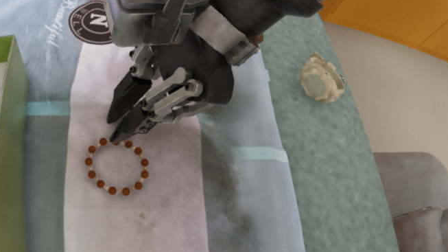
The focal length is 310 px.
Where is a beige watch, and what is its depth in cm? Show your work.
Location: (329, 84)
Opposite edges: (302, 66), (340, 95)
Apparent size = √((340 - 302)² + (95 - 66)²) = 48 px
Real size ≈ 6.1 cm
Depth = focal length × real size / apparent size = 310 × 6.1 / 48 = 39.4 cm
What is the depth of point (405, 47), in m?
1.55
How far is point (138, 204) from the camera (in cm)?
26.3
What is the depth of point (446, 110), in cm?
149.4
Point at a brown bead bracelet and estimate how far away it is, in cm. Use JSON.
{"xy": [144, 173], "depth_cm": 26.6}
